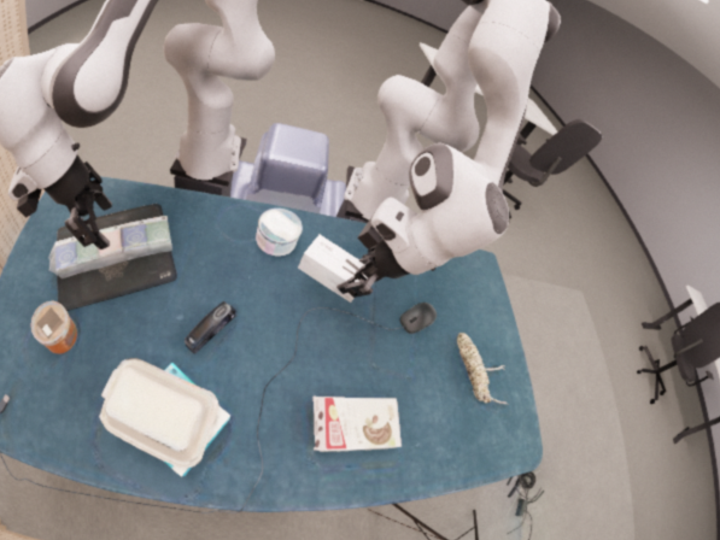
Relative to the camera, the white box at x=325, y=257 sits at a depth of 64 centimetres.
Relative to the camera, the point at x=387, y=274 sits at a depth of 56 centimetres.
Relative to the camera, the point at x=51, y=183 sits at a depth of 31 centimetres.
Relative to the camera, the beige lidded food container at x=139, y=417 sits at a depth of 38 centimetres.
